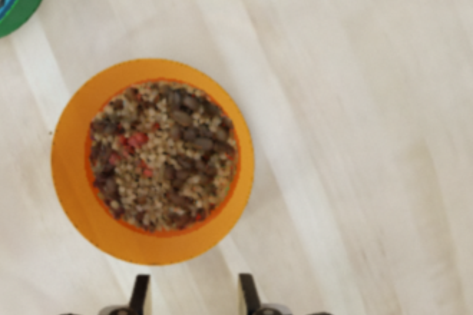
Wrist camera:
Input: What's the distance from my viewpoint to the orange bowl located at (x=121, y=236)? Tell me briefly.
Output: Roughly 27.5 centimetres.
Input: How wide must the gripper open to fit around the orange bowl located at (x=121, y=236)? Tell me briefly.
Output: Just about 12.3 centimetres.
